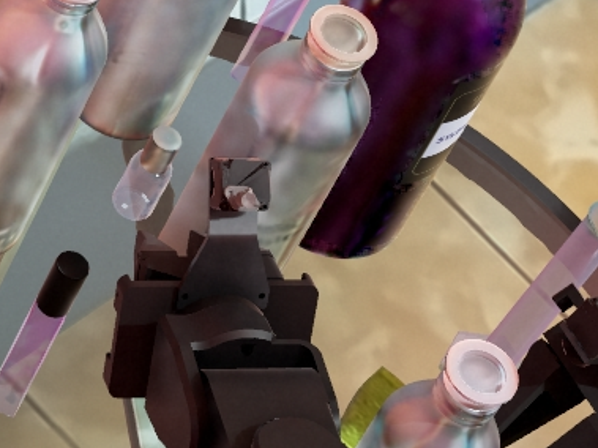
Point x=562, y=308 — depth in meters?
2.32m
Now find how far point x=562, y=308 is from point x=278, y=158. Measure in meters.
0.17m
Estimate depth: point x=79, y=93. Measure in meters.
2.28m
